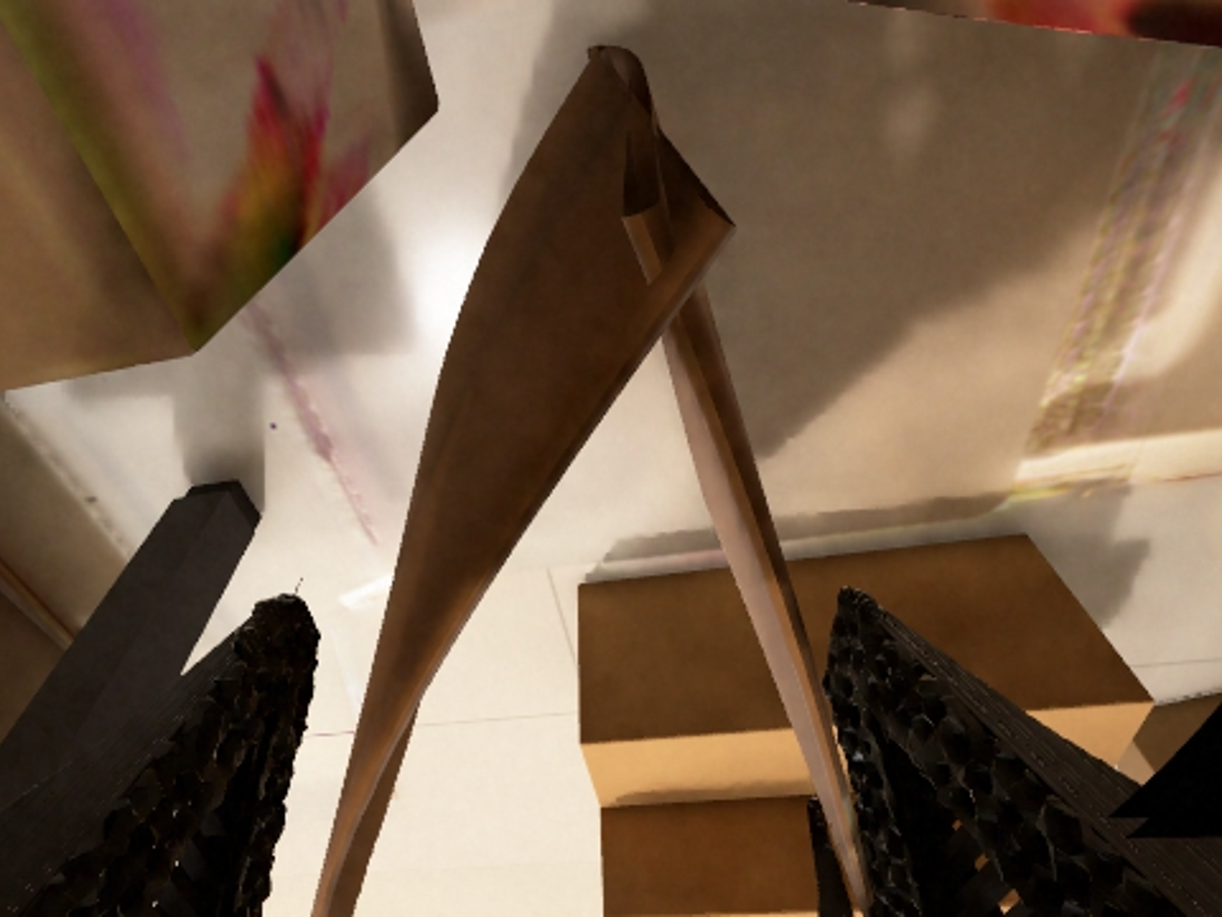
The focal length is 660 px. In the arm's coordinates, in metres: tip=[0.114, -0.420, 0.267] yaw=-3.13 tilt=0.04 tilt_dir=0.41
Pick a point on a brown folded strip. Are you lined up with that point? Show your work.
Brown folded strip: pixel (556, 253)
Going straight down, the gripper lands at: (570, 163)
Gap right in the picture ≈ -0.003 m
Gap up in the picture ≈ 0.046 m (measured parallel to the ground, though from here the point appears below the landing spot)
Picture right, in the arm's axes = (cos(yaw), sin(yaw)) = (cos(-3.13), sin(-3.13)) = (-1.000, -0.012)
Picture up, in the arm's axes = (-sin(yaw), cos(yaw)) = (0.012, -1.000)
Move = gap right · picture right + gap up · picture up = -0.003 · (-1.000, -0.012) + 0.046 · (0.012, -1.000) = (0.004, -0.046) m
Goal = tip + move = (0.114, -0.420) + (0.004, -0.046) = (0.118, -0.466) m
Distance to move = √(0.004² + (-0.046)²) = 0.046 m
Lined up (within 0.02 m)? 0.046 ≥ 0.02, so no
